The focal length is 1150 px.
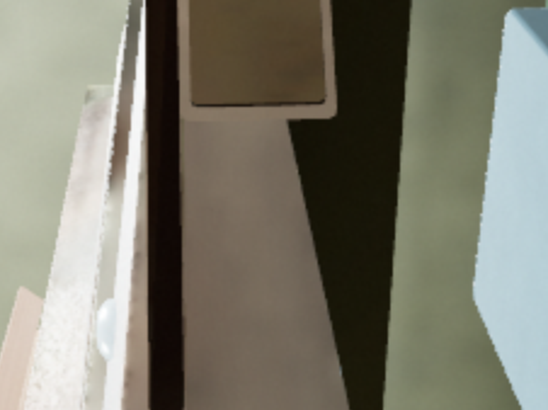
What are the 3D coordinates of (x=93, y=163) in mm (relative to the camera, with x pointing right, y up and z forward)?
(-83, 19, 521)

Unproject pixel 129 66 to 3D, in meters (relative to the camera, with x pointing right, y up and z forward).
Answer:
(-0.060, 0.058, 0.477)

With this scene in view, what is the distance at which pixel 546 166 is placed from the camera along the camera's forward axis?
7.0cm

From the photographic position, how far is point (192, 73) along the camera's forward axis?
112 millimetres

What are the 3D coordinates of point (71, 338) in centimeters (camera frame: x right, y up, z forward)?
(-7.1, -4.7, 39.6)

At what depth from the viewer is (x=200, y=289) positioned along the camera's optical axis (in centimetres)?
12.3

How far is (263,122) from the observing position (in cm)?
16.5

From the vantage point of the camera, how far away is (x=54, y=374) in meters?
0.377

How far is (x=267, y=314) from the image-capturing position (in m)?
0.119

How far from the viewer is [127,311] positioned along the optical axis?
4.71 inches

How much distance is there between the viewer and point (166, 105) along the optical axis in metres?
0.167

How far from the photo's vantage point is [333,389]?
0.354 ft

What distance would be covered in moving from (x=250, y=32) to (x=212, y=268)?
0.028 metres
